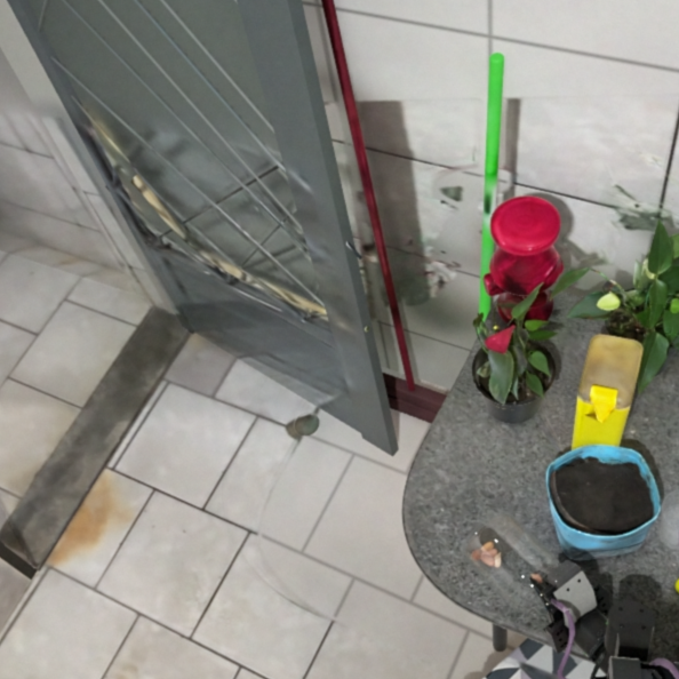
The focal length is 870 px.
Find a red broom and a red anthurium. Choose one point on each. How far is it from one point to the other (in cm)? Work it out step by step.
Red broom: at (399, 397), depth ≈ 237.1 cm
Red anthurium: at (502, 382), depth ≈ 132.6 cm
Difference across the image ≈ 8.6 cm
Depth difference = 237.1 - 132.6 = 104.5 cm
Distance = √(difference across the image² + depth difference²) = √(8.6² + 104.5²) = 104.9 cm
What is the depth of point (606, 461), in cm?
134.6
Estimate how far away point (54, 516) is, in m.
2.415
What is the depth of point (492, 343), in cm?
130.6
